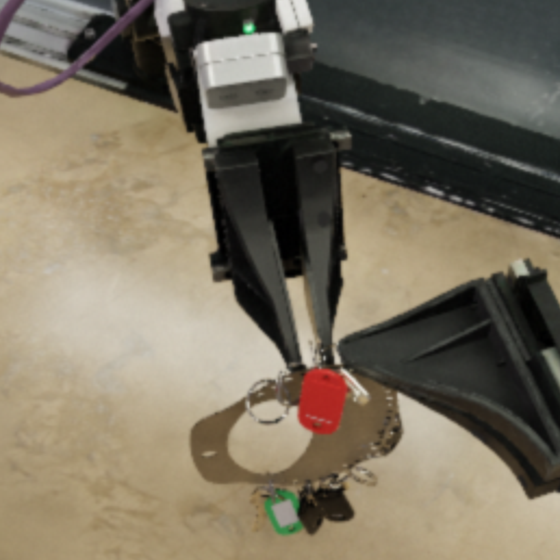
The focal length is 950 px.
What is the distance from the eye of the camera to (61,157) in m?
0.941

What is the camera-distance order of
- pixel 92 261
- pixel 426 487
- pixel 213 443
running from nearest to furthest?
pixel 213 443 < pixel 426 487 < pixel 92 261

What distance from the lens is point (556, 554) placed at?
738 millimetres

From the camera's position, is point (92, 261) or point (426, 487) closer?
point (426, 487)

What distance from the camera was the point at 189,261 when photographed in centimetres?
87.9

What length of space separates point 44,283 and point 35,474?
0.568ft

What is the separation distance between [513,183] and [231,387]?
0.338 m

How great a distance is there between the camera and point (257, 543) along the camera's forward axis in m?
0.751

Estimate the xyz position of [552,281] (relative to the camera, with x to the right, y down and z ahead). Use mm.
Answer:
(251, 1, 859)

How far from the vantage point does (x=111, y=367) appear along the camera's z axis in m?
0.828

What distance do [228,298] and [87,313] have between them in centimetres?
12.1

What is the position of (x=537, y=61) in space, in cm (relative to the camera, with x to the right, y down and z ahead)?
(27.6, -23.4, 98.7)

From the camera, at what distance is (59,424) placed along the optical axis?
2.641ft

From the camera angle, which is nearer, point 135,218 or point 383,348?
point 383,348

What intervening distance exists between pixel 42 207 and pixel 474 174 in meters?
0.411

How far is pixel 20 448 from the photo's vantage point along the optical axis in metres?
0.796

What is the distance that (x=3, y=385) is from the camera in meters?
0.823
